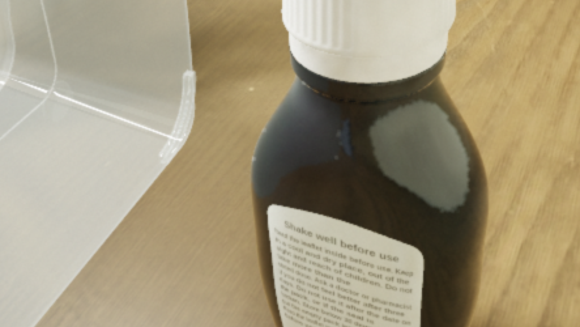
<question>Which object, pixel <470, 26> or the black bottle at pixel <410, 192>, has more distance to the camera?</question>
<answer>pixel <470, 26></answer>
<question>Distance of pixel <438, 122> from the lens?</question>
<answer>12.9 cm</answer>
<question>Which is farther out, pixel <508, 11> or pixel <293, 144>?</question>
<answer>pixel <508, 11></answer>
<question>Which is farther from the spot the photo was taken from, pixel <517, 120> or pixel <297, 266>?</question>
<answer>pixel <517, 120></answer>
